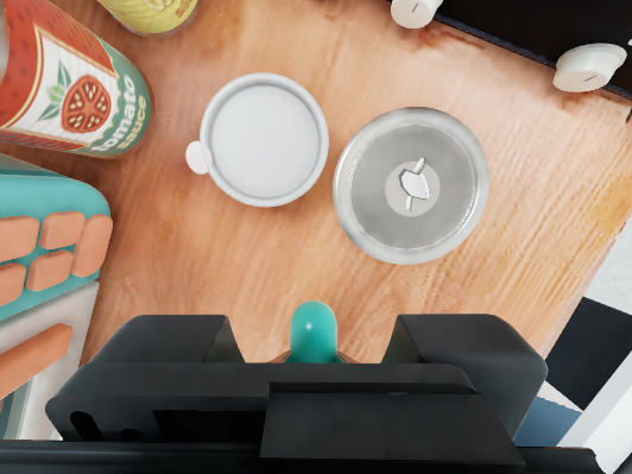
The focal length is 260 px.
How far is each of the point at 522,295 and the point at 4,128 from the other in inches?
11.59

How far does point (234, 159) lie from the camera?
133 mm

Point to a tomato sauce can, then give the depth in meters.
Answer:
(105, 89), 0.116 meters

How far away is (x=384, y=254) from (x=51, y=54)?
0.618ft

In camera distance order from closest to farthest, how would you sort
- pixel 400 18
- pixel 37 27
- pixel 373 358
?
pixel 37 27 → pixel 400 18 → pixel 373 358

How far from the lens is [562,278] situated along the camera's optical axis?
0.622ft

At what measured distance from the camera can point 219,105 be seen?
0.126 m

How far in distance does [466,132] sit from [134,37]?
0.213m

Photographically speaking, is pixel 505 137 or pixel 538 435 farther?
pixel 538 435

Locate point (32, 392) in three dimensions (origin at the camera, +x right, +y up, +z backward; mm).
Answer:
(-174, -94, -151)

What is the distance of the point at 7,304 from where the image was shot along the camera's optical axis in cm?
11.6

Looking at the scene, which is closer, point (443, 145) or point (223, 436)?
point (223, 436)

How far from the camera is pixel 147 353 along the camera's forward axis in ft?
0.133

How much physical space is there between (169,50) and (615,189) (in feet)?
0.989

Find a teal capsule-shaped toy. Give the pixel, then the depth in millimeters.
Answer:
(310, 330), 125 millimeters

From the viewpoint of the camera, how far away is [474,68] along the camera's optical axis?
0.160 m

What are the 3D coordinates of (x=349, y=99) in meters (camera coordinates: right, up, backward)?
(0.021, 0.088, -0.160)

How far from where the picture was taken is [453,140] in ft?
0.544

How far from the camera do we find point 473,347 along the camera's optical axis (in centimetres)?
4.2

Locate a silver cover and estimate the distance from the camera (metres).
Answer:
(437, 183), 0.168 metres
